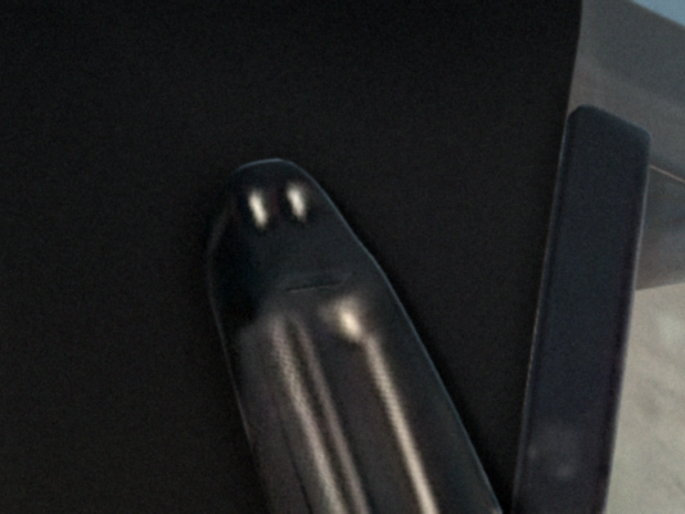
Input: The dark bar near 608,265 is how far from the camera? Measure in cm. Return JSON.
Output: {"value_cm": 43.3}
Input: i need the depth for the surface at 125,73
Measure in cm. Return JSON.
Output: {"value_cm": 40.6}
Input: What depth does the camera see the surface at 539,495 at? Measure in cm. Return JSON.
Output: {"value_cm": 40.5}
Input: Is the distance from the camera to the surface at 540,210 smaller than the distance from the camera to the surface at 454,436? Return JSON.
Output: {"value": false}
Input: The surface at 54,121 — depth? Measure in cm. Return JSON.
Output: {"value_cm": 39.6}
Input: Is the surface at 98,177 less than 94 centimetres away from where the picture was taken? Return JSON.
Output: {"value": true}
